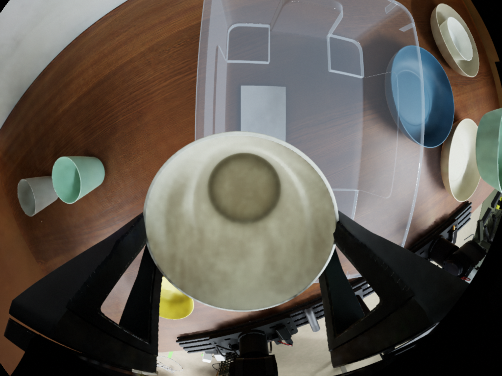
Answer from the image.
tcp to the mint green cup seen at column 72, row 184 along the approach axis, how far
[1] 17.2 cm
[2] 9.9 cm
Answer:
[1]
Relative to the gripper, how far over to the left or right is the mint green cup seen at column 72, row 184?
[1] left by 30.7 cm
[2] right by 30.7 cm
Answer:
[1]
